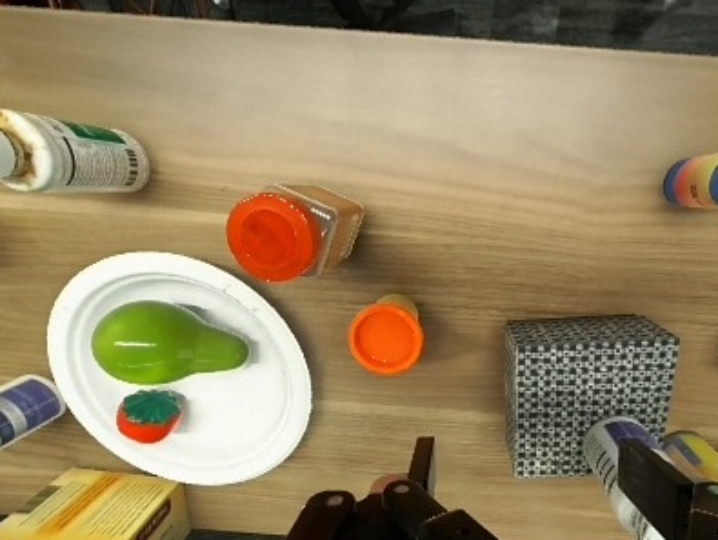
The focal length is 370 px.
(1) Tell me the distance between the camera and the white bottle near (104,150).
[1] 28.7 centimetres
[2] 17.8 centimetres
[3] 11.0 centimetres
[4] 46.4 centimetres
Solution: 1
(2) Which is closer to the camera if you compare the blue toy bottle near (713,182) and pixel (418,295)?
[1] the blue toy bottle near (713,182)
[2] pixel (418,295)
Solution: 1
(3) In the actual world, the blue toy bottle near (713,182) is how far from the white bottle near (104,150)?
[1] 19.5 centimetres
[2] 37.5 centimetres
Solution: 2
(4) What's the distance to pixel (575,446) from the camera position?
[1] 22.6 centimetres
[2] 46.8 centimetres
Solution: 1
